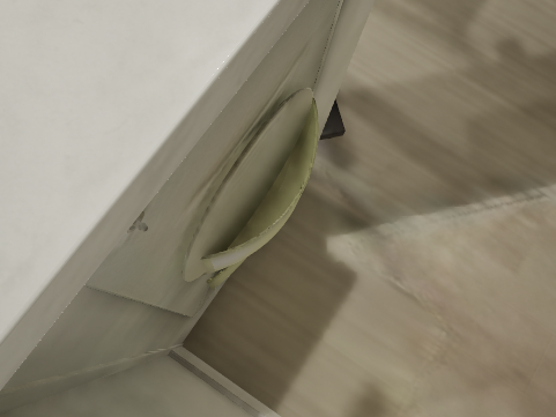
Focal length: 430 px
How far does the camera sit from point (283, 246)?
~1162 millimetres
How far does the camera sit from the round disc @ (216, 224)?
~484 millimetres
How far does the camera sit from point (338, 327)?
~1115 millimetres
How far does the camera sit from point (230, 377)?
~1061 millimetres
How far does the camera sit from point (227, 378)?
~1056 millimetres
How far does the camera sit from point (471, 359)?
~1119 millimetres
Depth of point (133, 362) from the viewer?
~600 millimetres
